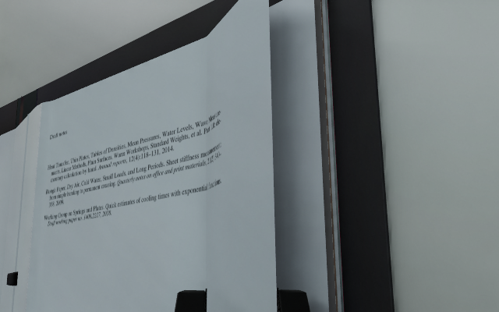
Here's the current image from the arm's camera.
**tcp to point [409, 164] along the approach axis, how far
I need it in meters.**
0.023 m

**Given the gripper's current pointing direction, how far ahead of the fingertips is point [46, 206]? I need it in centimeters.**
12.8 cm

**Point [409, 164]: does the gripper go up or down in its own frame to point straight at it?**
Up

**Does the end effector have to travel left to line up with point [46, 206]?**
Yes

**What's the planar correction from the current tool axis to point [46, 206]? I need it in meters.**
0.101 m to the left, then 0.041 m down

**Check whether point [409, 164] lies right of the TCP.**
Yes

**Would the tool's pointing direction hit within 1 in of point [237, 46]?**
No

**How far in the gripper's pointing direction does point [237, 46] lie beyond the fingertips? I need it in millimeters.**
73 mm

